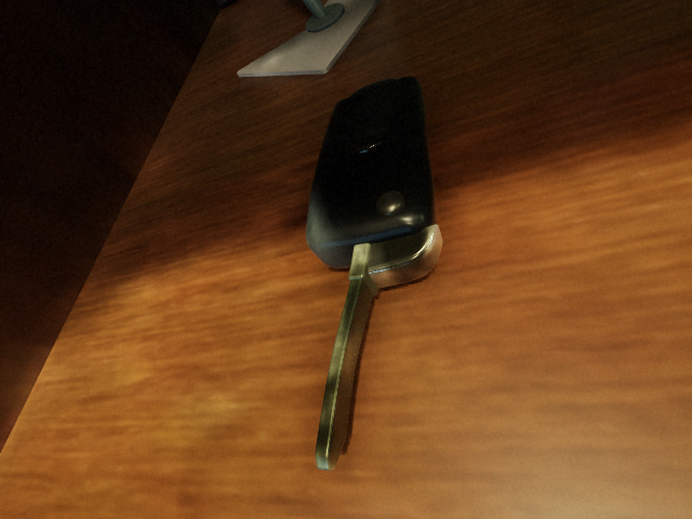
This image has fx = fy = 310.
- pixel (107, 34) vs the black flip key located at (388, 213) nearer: the black flip key located at (388, 213)
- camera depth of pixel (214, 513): 2.6 in
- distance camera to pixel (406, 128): 3.1 in
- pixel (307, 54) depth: 6.1 in
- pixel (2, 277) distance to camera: 4.2 in
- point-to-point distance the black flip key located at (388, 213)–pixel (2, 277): 5.2 in
